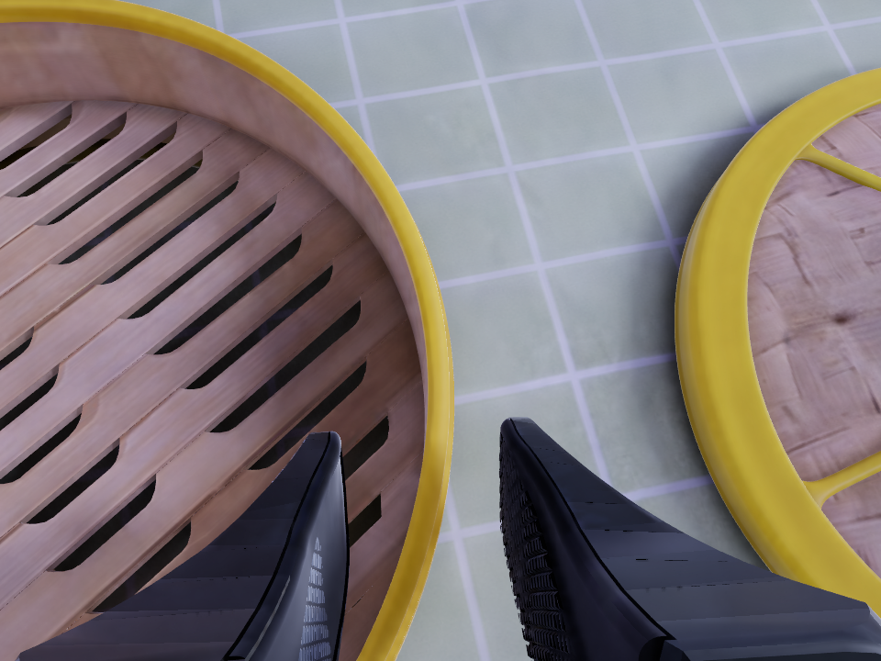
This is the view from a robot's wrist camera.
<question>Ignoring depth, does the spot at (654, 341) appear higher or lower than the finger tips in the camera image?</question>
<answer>Higher.</answer>
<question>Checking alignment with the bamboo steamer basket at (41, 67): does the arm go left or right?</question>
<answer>Left.</answer>
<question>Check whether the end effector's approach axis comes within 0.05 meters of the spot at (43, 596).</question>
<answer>No.</answer>
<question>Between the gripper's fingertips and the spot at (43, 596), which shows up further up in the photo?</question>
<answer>The gripper's fingertips.</answer>
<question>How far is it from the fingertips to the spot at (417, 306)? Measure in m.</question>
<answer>0.044 meters.</answer>
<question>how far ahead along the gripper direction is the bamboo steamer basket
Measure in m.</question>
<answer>0.103 meters.</answer>
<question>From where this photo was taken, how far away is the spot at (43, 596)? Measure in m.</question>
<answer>0.152 meters.</answer>
